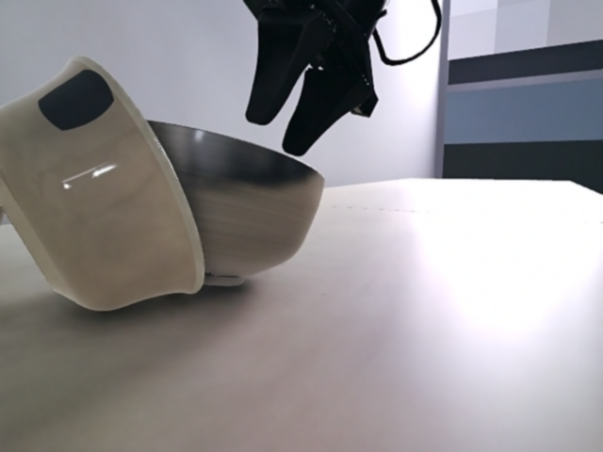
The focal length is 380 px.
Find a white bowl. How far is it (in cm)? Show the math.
Location: (118, 185)
Opposite edges: (29, 92), (156, 296)
Apparent size = sqrt((156 - 29)^2 + (296 - 92)^2) = 240 px
Actual size: about 9.8 cm
Depth = focal length * actual size / apparent size = 380 * 9.8 / 240 = 15.5 cm
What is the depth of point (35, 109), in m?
0.14
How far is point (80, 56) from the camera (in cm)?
16.0
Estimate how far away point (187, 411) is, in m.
0.11
